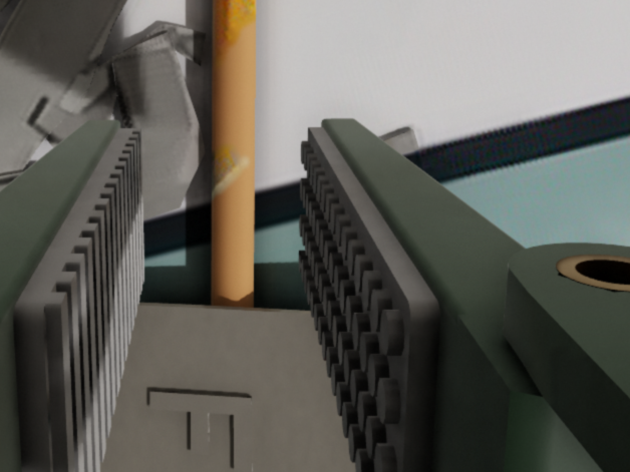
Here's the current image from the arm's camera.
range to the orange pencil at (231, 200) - 6 in.
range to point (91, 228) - 3 in.
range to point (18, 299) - 2 in.
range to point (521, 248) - 3 in.
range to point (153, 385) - 6 in.
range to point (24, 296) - 2 in.
